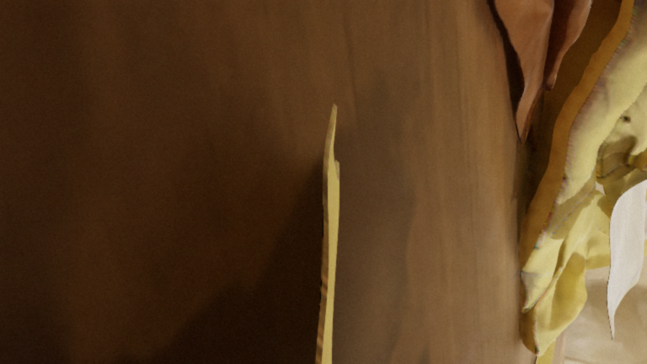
Question: How much distance separates the camera from the surface at x=623, y=78 (cm)? Just the number.
Answer: 32.8

Question: How far from the camera would you say the surface at x=526, y=60 is (cm)? Just the number.
Answer: 32.9

Question: In this picture, how far from the camera is the reddish-brown scrap near x=527, y=24 (cm)? Just the number.
Answer: 31.2

Question: 90 cm — is the white sheet near x=627, y=274 closer than that to the camera? Answer yes or no.
Answer: yes

Question: Give me the depth of the surface at x=329, y=187. Report lengths in cm. Just the number.
Answer: 12.3

Question: What is the direct line distance between the white sheet near x=627, y=274 and the reddish-brown scrap near x=527, y=24 (cm)? Just the number.
Answer: 18.9

Question: Which is closer to the camera if you compare the surface at x=521, y=339 and the surface at x=521, y=22?
Answer: surface at x=521, y=22

Question: Find the depth of the surface at x=591, y=117. Report lengths in cm. Just the number.
Answer: 34.8

